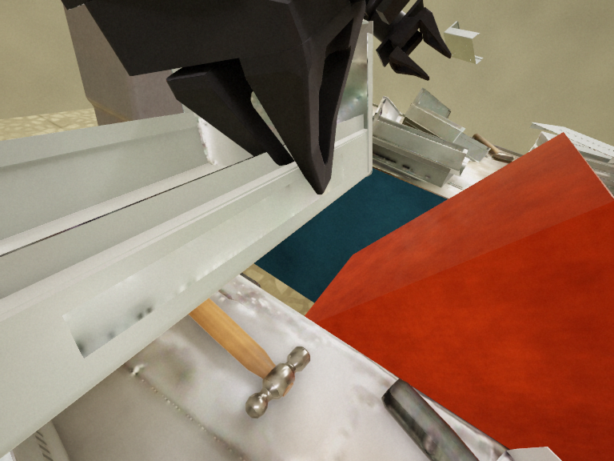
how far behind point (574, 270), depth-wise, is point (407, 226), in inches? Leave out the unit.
12.3

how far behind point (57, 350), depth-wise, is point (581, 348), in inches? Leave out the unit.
8.5

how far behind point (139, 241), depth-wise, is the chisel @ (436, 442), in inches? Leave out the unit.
7.4

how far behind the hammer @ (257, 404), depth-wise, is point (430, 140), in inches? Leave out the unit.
19.5

